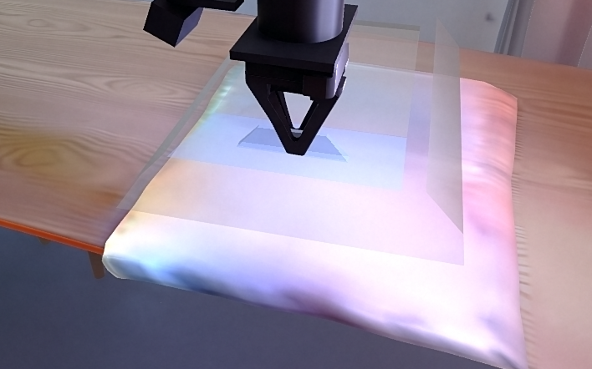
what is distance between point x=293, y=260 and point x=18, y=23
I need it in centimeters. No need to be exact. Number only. 71
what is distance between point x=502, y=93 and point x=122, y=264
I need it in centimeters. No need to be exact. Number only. 52
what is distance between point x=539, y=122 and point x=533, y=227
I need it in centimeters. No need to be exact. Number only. 21
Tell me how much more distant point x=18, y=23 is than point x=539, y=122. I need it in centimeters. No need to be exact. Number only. 21
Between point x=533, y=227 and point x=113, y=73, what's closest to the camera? point x=533, y=227
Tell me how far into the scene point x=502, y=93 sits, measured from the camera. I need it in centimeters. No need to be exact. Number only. 70
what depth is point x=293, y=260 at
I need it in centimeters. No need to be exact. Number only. 44
